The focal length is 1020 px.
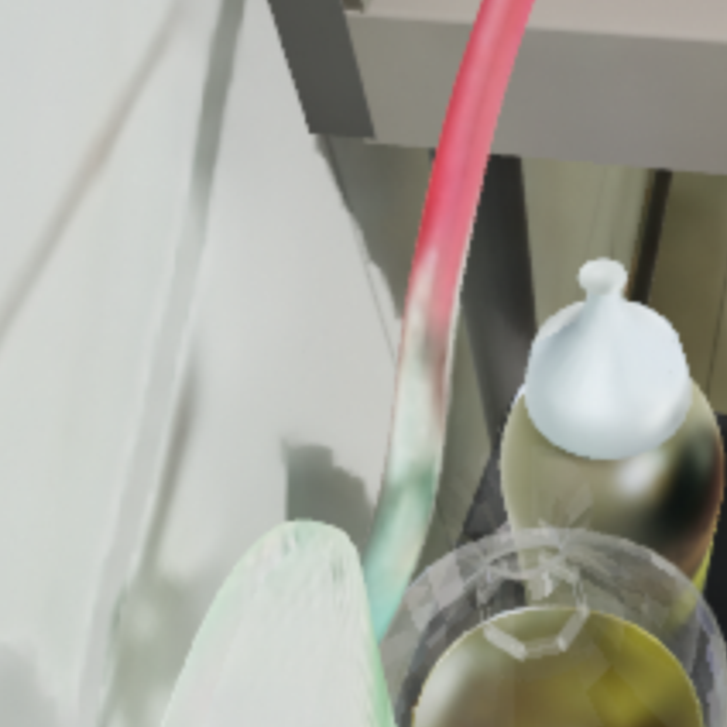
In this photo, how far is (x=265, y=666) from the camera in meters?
0.116

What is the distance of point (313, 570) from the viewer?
12.2 centimetres

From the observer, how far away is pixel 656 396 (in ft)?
0.805

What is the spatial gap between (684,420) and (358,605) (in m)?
0.160

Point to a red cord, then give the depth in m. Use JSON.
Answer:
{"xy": [430, 282], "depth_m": 0.169}

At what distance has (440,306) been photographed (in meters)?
0.168

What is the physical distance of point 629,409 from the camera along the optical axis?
245 millimetres

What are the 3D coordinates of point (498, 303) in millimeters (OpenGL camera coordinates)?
(61, 26, -465)

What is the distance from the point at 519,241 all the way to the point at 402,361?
0.290 metres

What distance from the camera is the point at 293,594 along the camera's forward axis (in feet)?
0.396

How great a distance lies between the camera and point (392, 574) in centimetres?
15.4

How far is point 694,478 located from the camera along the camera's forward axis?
26.4 cm

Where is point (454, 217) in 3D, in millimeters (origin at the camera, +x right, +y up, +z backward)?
(15, 23, -172)
